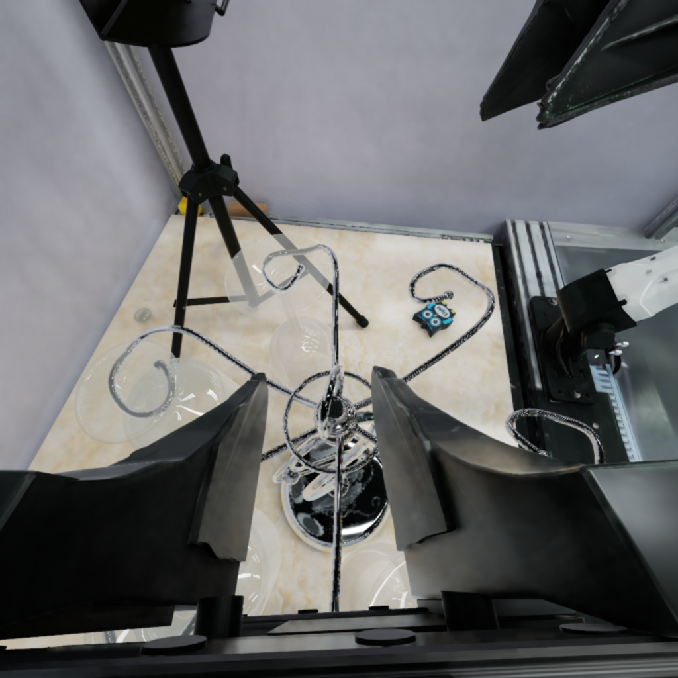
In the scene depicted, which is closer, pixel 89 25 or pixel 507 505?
pixel 507 505

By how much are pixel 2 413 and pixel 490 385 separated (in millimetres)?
704

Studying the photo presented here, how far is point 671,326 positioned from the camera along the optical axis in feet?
1.912

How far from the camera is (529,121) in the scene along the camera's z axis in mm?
558

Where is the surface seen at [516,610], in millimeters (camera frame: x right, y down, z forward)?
(35, 53, 64)

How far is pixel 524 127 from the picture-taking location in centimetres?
56.7

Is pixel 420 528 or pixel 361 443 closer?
pixel 420 528

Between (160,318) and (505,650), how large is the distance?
0.666 m

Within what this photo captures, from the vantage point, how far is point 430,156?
0.630 metres

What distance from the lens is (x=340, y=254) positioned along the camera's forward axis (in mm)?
676

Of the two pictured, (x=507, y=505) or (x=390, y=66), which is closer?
(x=507, y=505)

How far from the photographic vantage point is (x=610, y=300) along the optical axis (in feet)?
1.363

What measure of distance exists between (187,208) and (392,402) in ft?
1.244

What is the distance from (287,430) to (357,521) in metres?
0.305

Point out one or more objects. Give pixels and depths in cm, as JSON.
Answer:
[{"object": "silver wine glass rack", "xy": [336, 468], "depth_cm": 16.6}, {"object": "black music stand", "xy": [145, 24], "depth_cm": 13.5}, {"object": "clear wine glass", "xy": [310, 340], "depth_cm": 28.6}]

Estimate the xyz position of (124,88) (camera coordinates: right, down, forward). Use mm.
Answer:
(-378, -442, 579)

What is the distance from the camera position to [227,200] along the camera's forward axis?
2.578ft

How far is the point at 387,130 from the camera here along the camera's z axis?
1.962ft
